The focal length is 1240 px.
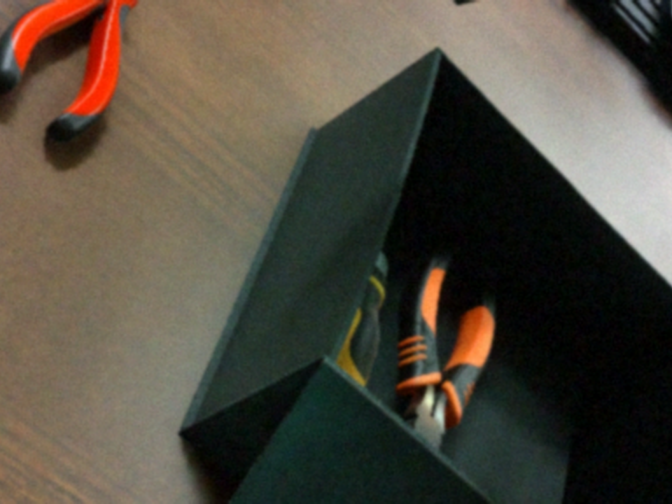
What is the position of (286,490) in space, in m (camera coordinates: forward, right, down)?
(0.392, -0.016, 0.075)

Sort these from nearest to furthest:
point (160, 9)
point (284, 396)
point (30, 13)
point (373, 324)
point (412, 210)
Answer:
point (284, 396) < point (30, 13) < point (373, 324) < point (160, 9) < point (412, 210)

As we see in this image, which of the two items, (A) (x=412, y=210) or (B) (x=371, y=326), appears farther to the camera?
(A) (x=412, y=210)

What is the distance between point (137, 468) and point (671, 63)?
54.8 centimetres

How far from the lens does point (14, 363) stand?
41.8cm

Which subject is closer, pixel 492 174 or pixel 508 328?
pixel 492 174

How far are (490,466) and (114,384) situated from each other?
0.650 feet

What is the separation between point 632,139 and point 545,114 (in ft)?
0.311

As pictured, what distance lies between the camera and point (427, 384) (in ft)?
1.742

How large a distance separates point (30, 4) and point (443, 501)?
250mm

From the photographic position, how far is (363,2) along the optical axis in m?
0.654

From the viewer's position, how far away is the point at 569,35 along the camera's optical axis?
803 mm

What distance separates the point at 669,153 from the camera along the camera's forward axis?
0.835 m

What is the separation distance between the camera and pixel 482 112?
0.545 m

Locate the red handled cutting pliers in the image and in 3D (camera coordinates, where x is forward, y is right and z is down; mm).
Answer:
(74, 125), at (462, -98, -47)

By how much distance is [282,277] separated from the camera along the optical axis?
1.609 ft

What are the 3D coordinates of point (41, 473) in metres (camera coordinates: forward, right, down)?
(0.408, -0.097, 0.073)

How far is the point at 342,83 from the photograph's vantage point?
24.09 inches
